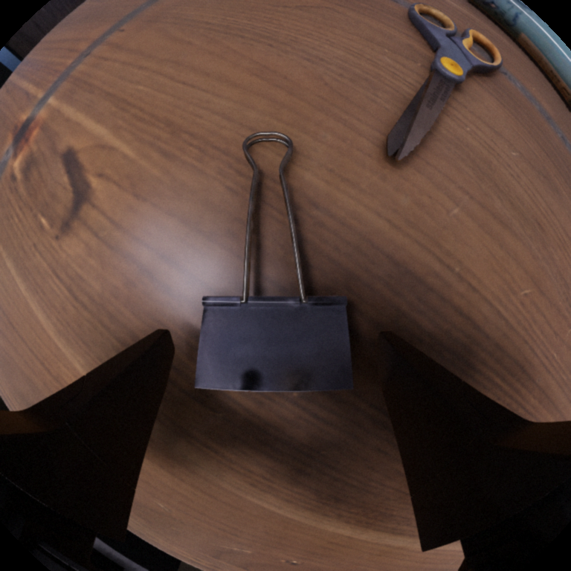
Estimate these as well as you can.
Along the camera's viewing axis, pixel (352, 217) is 9.9 centimeters out.
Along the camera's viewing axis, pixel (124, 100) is 10.0 centimeters out.
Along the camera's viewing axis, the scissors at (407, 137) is 9.0 centimeters out.
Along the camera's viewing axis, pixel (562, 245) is 9.9 centimeters out.
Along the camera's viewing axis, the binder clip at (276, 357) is 7.9 centimeters out.
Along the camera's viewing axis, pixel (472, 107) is 10.0 centimeters out.
